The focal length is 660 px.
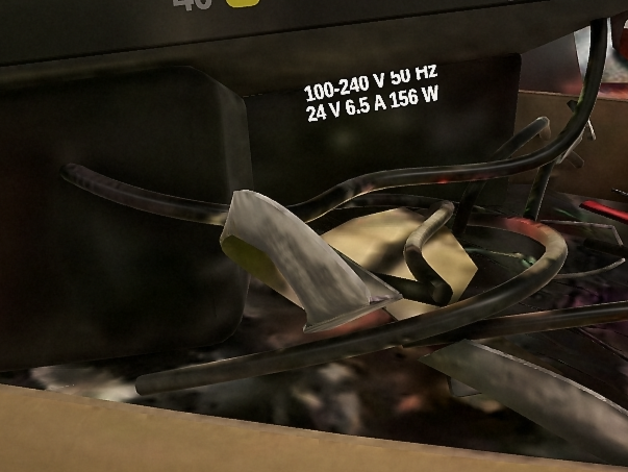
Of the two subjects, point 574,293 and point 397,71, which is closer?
point 574,293

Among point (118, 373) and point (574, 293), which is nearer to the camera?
point (118, 373)

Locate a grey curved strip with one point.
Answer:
(513,375)

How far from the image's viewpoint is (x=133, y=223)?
0.685ft

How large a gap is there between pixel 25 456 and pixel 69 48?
0.098 metres

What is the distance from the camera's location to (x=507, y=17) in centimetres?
20.2

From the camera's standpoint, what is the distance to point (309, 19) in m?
0.176

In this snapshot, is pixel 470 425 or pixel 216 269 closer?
pixel 470 425

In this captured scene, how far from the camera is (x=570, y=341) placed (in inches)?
9.36

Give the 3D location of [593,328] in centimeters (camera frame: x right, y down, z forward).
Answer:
(10.2, 3.4, 24.3)

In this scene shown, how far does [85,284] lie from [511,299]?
0.136m

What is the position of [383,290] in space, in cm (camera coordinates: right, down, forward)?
(1.8, 1.4, 16.8)

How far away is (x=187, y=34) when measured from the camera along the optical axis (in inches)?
6.77

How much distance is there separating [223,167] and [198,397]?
7.4 centimetres

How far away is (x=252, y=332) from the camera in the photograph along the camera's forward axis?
0.247 m

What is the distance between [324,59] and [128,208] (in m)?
0.085

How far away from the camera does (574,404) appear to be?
0.142 metres

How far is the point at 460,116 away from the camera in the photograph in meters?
0.304
